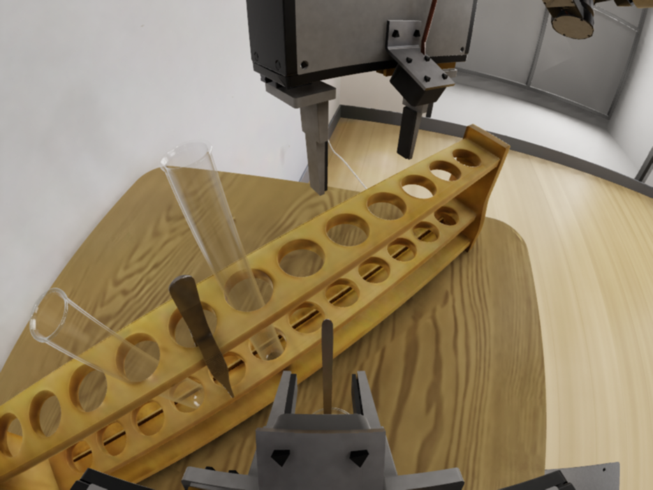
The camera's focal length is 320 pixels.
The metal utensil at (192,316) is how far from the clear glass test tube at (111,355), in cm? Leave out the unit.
4.2
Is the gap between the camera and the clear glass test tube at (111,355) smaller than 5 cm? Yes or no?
No
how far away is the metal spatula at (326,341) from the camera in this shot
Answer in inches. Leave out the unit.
7.2
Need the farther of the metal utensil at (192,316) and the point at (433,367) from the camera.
point at (433,367)
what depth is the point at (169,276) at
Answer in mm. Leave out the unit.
337
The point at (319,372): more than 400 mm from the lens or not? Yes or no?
No
